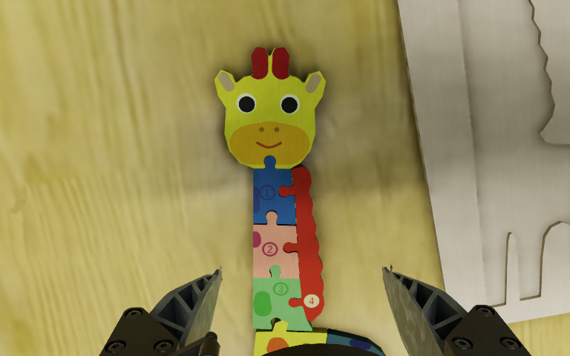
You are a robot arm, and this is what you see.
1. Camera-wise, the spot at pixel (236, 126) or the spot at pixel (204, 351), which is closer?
The spot at pixel (204, 351).
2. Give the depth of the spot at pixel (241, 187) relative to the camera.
29.0 centimetres.
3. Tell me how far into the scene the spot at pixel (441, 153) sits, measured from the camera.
27.8 centimetres.
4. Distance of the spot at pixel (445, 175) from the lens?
28.2 centimetres.
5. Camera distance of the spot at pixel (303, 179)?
28.2 centimetres.
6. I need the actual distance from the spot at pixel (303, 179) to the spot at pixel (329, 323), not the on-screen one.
11.0 centimetres.
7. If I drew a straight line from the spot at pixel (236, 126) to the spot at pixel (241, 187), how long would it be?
4.1 centimetres.
